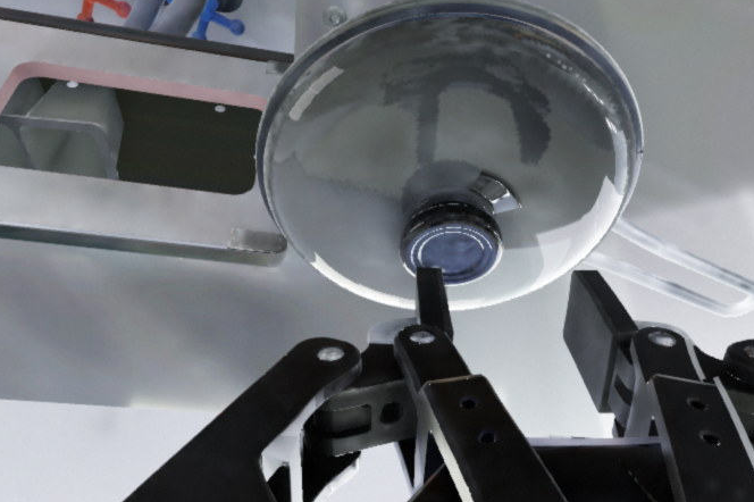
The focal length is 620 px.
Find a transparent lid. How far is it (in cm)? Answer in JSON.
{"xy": [517, 115], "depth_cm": 16.5}
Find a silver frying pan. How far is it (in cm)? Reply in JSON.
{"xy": [738, 307], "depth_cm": 26.2}
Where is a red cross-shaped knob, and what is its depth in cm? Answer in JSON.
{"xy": [123, 9], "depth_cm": 49.0}
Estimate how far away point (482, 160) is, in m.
0.176
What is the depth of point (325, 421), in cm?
12.1
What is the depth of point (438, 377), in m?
0.110
